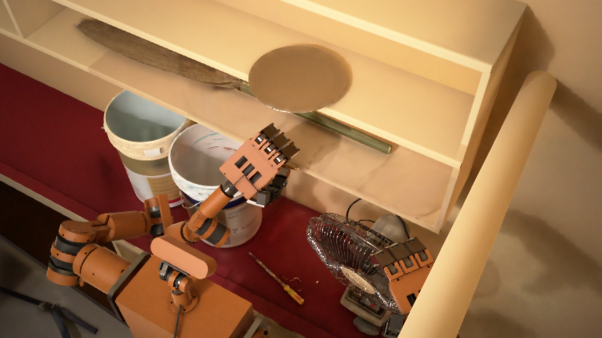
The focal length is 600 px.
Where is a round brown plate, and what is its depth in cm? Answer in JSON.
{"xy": [304, 85], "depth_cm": 157.1}
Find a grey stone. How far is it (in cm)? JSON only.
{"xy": [368, 329], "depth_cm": 202.0}
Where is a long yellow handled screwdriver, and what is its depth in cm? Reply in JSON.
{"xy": [289, 289], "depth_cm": 211.6}
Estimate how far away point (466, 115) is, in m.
1.503
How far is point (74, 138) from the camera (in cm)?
258.8
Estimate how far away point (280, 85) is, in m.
1.571
